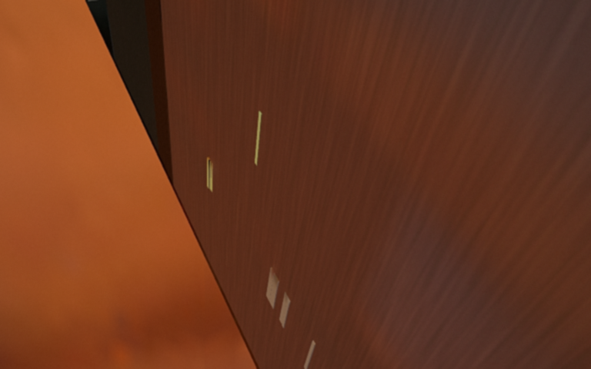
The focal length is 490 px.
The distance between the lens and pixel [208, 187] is 2.4 m.
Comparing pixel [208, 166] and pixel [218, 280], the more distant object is pixel [218, 280].
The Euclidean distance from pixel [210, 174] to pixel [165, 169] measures 1.1 m.
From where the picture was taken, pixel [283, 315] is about 1.9 m away.
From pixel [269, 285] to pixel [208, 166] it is 0.7 m.
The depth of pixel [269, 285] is 2.0 m.
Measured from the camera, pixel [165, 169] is 3.4 m away.
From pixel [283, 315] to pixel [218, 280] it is 1.0 m.
